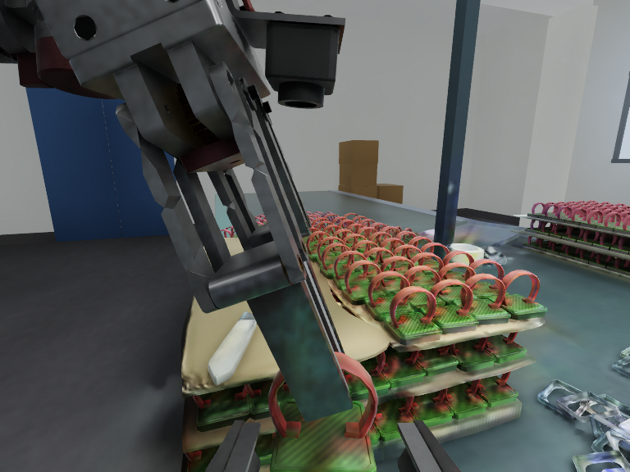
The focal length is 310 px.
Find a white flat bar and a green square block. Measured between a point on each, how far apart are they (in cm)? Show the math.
White flat bar: at (238, 340), depth: about 29.5 cm
Green square block: at (398, 325), depth: about 31.1 cm
Gap across the image: about 15.5 cm
Depth gap = 31.1 - 29.5 = 1.6 cm
Straight-line distance = sqrt(gap across the image^2 + depth gap^2) = sqrt(15.5^2 + 1.6^2) = 15.6 cm
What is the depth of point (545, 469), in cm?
30.6
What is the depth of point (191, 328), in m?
0.332
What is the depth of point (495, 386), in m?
0.380
